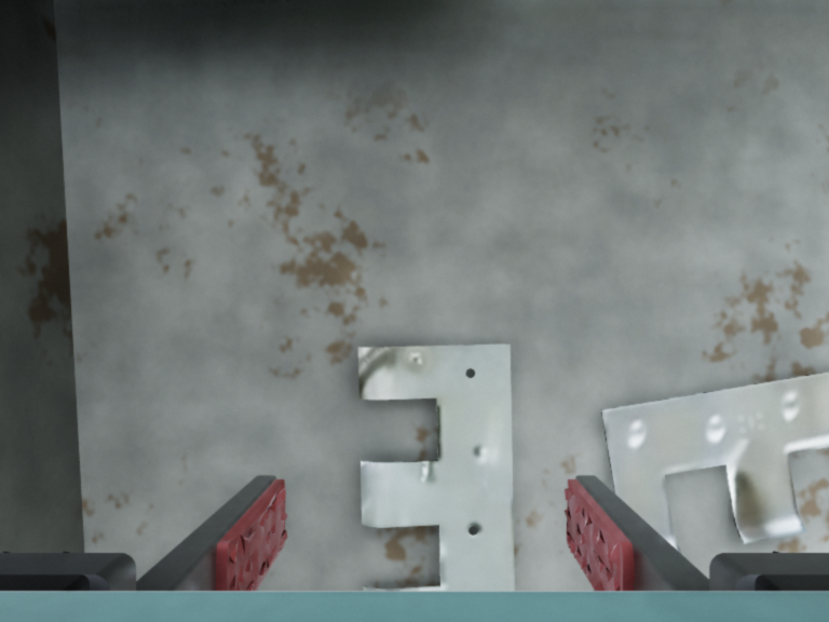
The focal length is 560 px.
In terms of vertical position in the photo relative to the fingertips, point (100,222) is further up.
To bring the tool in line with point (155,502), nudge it left.
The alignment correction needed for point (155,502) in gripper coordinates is 9.3 cm to the left and 1.6 cm down.
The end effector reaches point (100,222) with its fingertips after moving 11.1 cm to the left, 8.0 cm up and 5.1 cm forward.
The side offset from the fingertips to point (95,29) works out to 11.3 cm to the left.
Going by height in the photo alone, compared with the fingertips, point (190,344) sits higher.
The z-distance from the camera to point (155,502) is 19.2 cm.
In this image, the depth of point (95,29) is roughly 19.0 cm.
